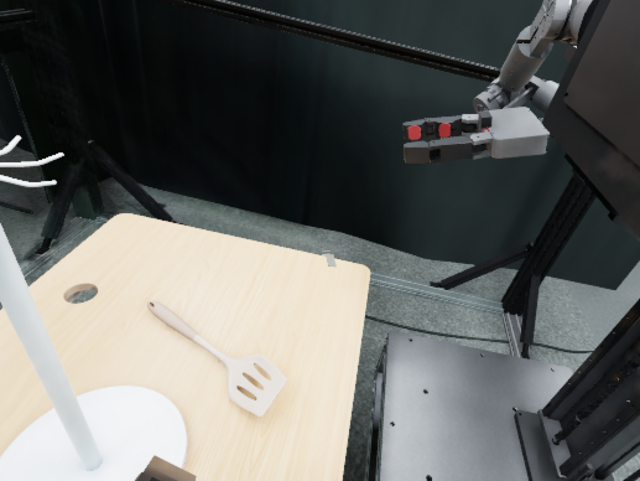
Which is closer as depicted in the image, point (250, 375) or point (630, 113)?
point (630, 113)

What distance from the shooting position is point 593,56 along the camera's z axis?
0.421 metres

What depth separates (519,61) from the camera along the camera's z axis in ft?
2.491

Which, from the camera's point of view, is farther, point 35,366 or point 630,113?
point 35,366

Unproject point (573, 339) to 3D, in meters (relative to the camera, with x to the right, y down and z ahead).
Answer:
(1.173, 0.453, 1.605)

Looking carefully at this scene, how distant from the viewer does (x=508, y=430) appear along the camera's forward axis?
0.808 m

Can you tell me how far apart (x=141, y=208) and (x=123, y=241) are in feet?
3.997

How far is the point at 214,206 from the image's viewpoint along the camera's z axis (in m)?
2.092

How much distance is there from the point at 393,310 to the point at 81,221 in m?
1.428

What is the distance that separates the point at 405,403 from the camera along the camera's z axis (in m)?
0.841

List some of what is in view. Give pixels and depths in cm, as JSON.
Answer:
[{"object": "white utensil stand", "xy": [93, 469], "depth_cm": 51.2}, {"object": "beige slotted spatula", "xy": [265, 401], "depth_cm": 57.8}]

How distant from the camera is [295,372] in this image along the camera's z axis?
657 mm

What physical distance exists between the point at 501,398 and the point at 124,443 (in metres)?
0.777

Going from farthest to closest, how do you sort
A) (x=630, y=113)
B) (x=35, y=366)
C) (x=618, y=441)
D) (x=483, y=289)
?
(x=483, y=289), (x=618, y=441), (x=35, y=366), (x=630, y=113)

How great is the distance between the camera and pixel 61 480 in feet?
1.650

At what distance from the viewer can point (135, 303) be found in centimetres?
74.3

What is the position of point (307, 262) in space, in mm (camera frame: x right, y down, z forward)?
(-20, 50, 885)

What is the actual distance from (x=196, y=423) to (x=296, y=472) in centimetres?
16.1
